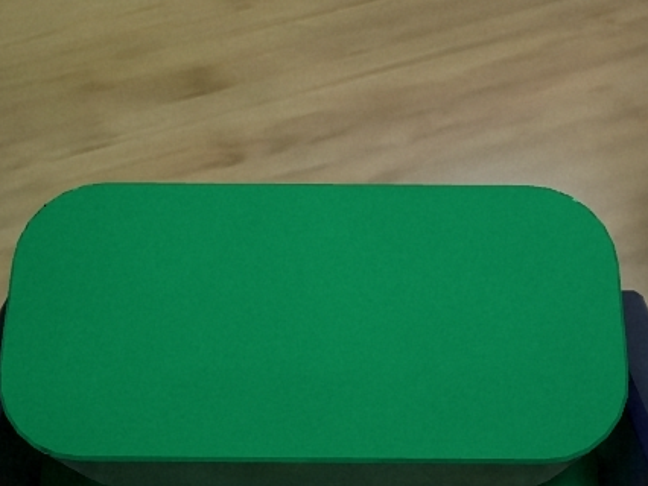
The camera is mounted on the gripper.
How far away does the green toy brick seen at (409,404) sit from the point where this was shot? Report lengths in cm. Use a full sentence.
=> The green toy brick seen at (409,404) sits 9.5 cm from the camera.
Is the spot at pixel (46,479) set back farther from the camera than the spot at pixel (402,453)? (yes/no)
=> yes
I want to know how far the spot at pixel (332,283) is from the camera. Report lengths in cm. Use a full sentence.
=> Looking through the camera, the spot at pixel (332,283) is about 9.9 cm away.
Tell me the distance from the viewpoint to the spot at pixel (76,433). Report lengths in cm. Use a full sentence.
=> Looking through the camera, the spot at pixel (76,433) is about 9.5 cm away.
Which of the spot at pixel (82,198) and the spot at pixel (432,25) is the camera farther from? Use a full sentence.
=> Measured from the camera, the farther of the spot at pixel (82,198) and the spot at pixel (432,25) is the spot at pixel (432,25).
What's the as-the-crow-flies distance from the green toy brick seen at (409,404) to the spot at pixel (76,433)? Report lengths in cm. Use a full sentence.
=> The distance separating the green toy brick seen at (409,404) and the spot at pixel (76,433) is roughly 3.1 cm.
